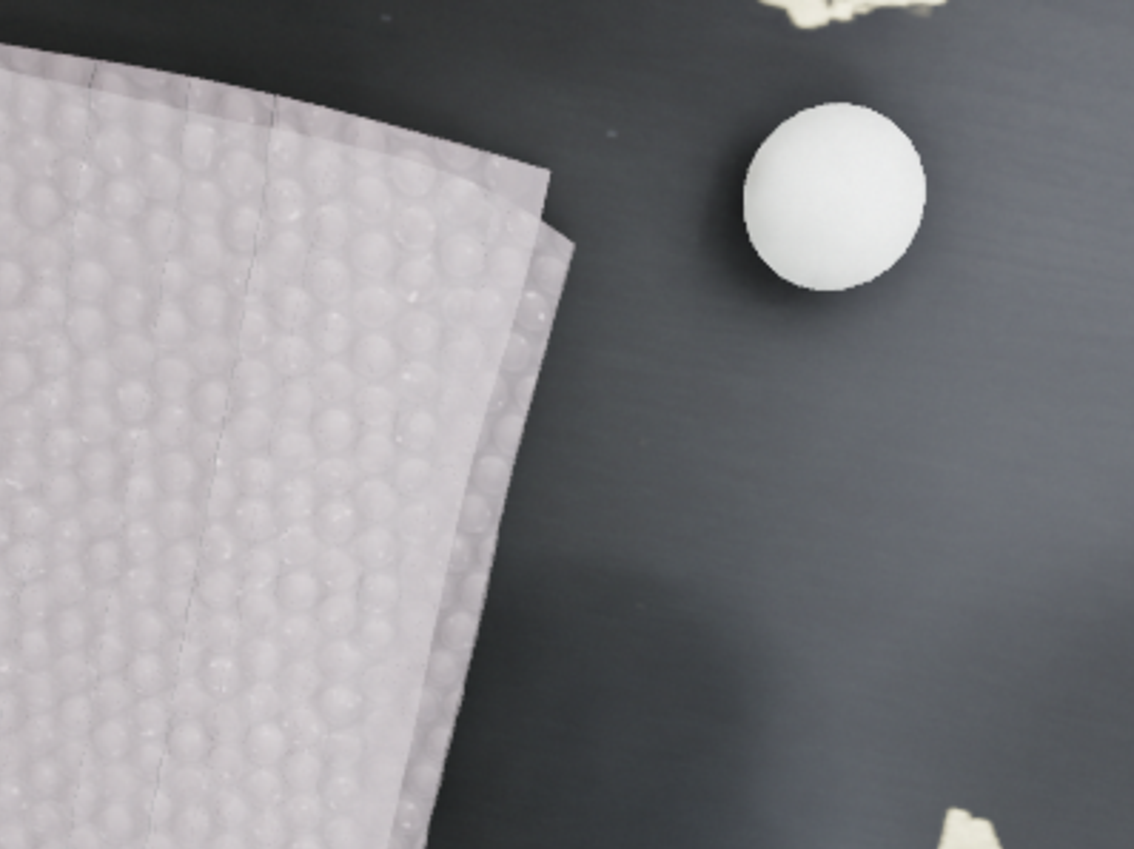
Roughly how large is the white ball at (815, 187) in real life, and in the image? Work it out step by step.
Physical span ≈ 3.7 cm
Opposite edges: (755, 157), (912, 236)
Span in the image = sqrt((912 - 755)^2 + (236 - 157)^2) = 176 px
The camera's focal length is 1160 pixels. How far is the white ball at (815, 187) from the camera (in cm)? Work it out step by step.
Distance = focal length * physical span / span in the image = 1160 * 3.7 / 176 = 24.4 cm
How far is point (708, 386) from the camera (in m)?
0.282
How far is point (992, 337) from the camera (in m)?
0.275
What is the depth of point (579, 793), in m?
0.302
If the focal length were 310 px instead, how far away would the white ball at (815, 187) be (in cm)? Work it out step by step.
Distance = focal length * physical span / span in the image = 310 * 3.7 / 176 = 6.5 cm
